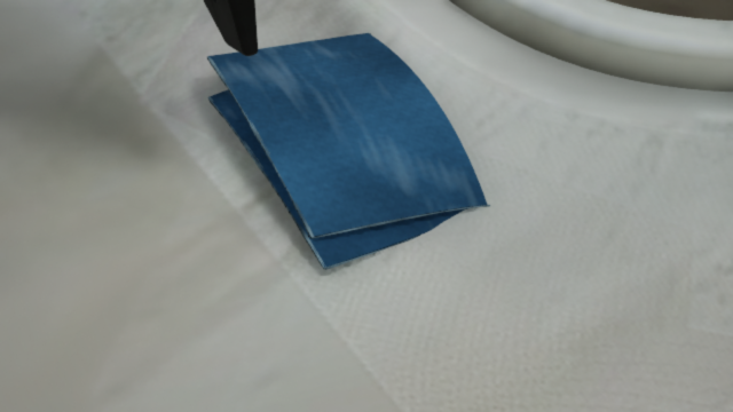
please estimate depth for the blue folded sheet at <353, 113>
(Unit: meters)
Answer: 0.767
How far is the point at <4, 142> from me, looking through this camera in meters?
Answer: 0.771
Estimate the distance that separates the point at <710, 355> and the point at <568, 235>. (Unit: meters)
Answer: 0.053
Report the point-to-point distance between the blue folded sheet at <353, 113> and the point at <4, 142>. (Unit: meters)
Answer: 0.095
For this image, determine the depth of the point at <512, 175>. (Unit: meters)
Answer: 0.769
